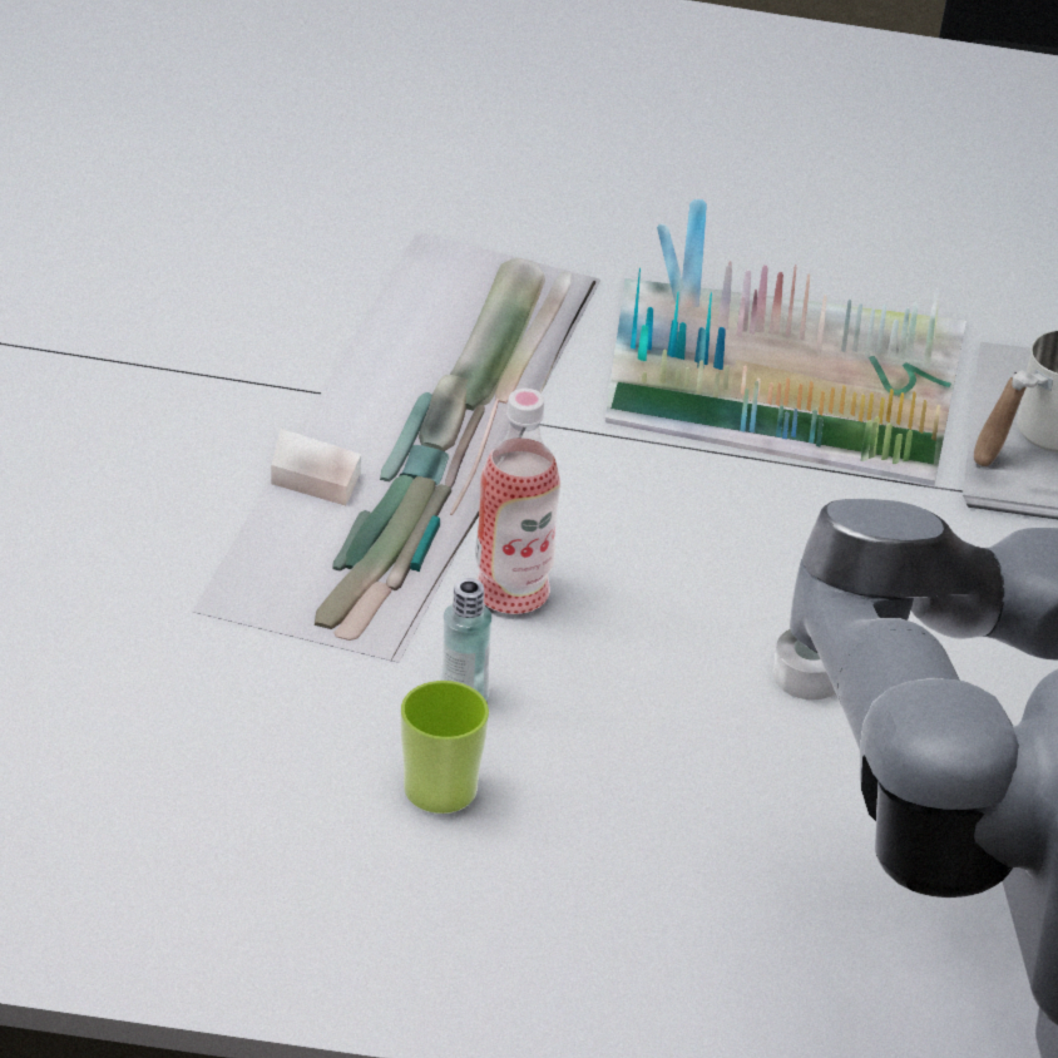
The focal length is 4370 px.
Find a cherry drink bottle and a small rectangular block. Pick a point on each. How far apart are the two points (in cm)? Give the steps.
Cherry drink bottle: pixel (505, 509), depth ≈ 373.1 cm
Small rectangular block: pixel (292, 465), depth ≈ 390.1 cm
Offset in the image plane ≈ 20.7 cm
Depth offset = 390.1 - 373.1 = 17.0 cm
Total distance = √(offset in the image plane² + depth offset²) = √(20.7² + 17.0²) = 26.8 cm
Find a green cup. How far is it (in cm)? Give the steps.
Location: (446, 713)
Opposite edges: (445, 680), (445, 813)
Size in the image = 813 - 680 = 133 px
True size ≈ 11.0 cm
Distance from the camera = focal length · true size / size in the image = 4370 · 11.0 / 133 = 361.4 cm
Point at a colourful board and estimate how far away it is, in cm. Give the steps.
Location: (848, 394)
Opposite edges: (622, 305), (957, 369)
Size in the image = √((957 - 622)² + (369 - 305)²) = 341 px
True size ≈ 32.5 cm
Distance from the camera = focal length · true size / size in the image = 4370 · 32.5 / 341 = 416.5 cm
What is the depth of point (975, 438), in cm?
404.0
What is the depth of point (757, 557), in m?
3.91
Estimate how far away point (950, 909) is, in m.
3.60
